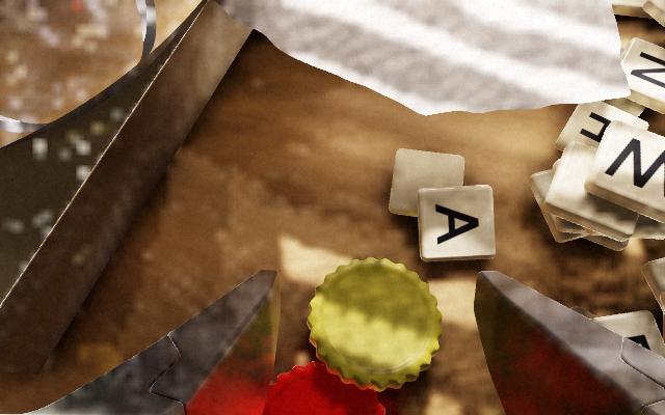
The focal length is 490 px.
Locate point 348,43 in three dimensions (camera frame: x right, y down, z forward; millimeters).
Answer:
(4, -42, 124)

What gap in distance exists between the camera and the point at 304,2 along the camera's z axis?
0.427 ft

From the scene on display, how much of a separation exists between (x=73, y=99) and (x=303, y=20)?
0.067 meters

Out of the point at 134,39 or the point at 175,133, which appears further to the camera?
the point at 175,133

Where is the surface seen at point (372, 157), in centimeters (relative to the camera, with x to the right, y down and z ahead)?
(1.2, -1.4, 14.0)

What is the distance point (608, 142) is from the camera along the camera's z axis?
10.8cm

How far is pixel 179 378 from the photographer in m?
0.062

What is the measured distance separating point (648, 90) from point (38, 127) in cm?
14.8

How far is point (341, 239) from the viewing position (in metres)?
0.131

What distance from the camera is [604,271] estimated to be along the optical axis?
12.3cm

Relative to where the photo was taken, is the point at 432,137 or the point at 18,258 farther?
the point at 432,137

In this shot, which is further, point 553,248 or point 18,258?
point 553,248

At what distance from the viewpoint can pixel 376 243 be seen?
13.0 centimetres

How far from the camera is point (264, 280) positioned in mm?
99

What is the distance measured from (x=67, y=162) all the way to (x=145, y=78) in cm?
2.8

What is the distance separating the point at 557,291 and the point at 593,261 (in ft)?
0.042

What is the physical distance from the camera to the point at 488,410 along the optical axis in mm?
113
